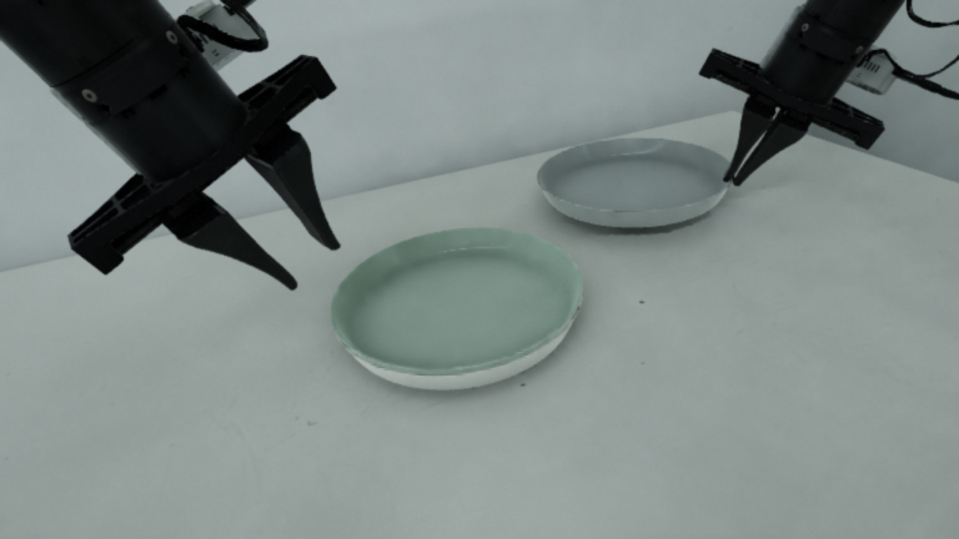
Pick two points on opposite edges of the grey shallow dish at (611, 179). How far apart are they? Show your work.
Real size: about 18.1 cm
Edge pixels: (538, 182), (731, 182)
Apparent size = 731 - 538 = 193 px
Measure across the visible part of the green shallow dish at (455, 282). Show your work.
Real size: about 18.5 cm
Edge pixels: (331, 322), (583, 280)
Apparent size = sqrt((583 - 331)^2 + (322 - 280)^2) = 255 px
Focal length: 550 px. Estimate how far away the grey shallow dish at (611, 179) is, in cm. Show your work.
Distance = focal length * real size / apparent size = 550 * 18.1 / 193 = 51.6 cm
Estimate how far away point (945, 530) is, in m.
0.247
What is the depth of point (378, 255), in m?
0.463
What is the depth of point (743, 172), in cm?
48.3
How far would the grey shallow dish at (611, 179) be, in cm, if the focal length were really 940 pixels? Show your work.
Distance = focal length * real size / apparent size = 940 * 18.1 / 193 = 88.2 cm
